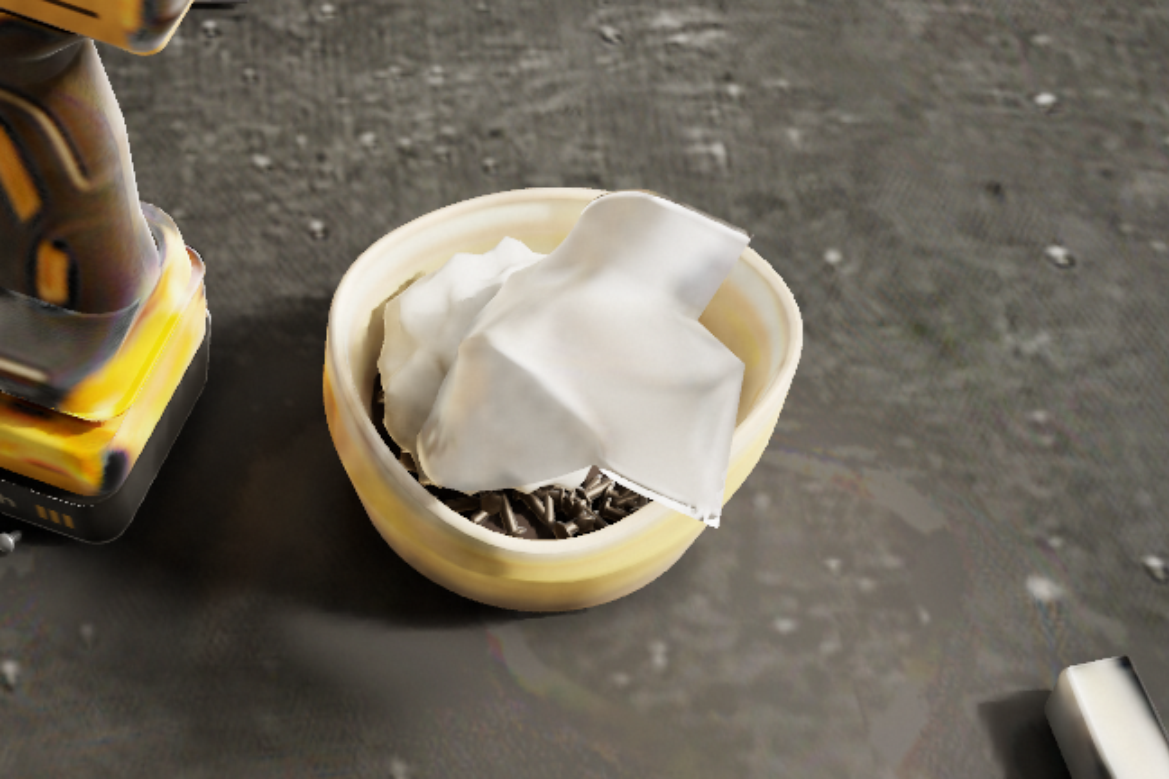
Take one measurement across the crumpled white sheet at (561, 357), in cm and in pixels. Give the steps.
Physical span: about 6.3 cm
Edge pixels: (545, 484), (581, 213)
Span in pixels = sqrt((581 - 545)^2 + (484 - 213)^2) = 273 px
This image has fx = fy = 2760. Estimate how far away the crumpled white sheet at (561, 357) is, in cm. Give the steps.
Depth = focal length * physical span / span in pixels = 2760 * 6.3 / 273 = 63.7 cm
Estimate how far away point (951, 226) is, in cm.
79.9
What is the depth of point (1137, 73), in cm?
84.8
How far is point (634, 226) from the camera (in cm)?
60.3
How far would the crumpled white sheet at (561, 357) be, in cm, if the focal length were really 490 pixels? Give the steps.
Depth = focal length * physical span / span in pixels = 490 * 6.3 / 273 = 11.3 cm
